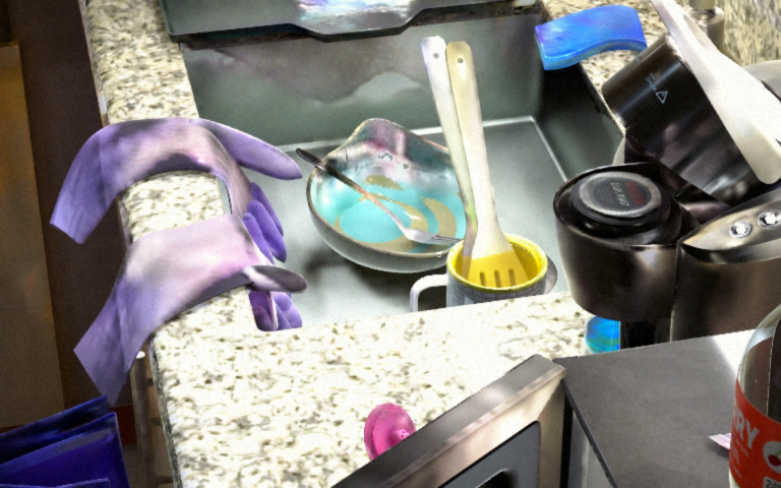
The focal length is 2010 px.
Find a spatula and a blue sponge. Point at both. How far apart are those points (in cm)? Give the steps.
Spatula: at (448, 130), depth ~ 185.5 cm
Blue sponge: at (590, 36), depth ~ 200.0 cm
Gap in the image plane ~ 17.8 cm
Depth gap = 200.0 - 185.5 = 14.5 cm
Straight-line distance = sqrt(gap in the image plane**2 + depth gap**2) = sqrt(17.8**2 + 14.5**2) = 23.0 cm
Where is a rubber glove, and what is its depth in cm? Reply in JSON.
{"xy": [118, 156], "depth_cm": 183.4}
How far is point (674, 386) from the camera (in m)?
1.106
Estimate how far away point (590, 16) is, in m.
2.033
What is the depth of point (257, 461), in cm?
149.4
